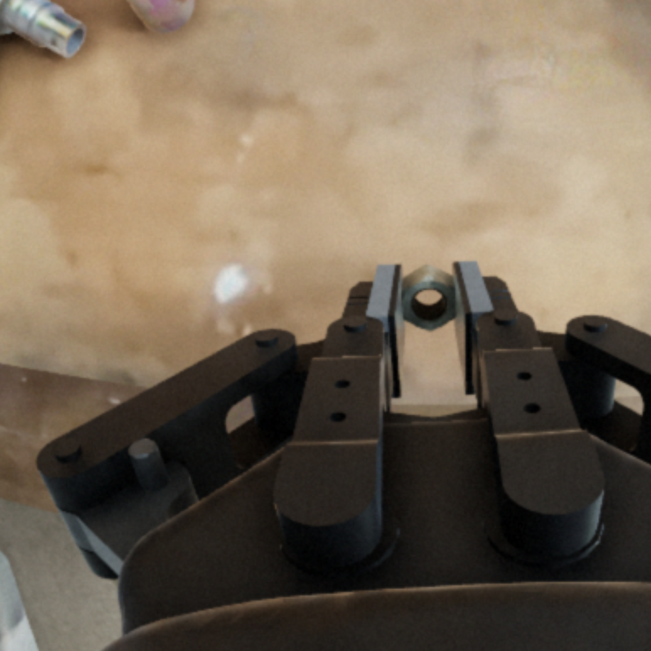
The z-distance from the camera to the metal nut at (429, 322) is 0.152 metres.
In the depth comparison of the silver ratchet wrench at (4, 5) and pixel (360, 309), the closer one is pixel (360, 309).
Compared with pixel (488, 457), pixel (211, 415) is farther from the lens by 0.023 metres.
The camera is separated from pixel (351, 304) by 0.142 metres.
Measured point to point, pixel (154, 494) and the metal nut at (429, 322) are 0.091 metres apart.
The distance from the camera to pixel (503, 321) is 0.110 metres.
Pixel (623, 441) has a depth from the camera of 0.099 metres.
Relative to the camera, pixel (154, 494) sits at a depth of 0.087 metres.
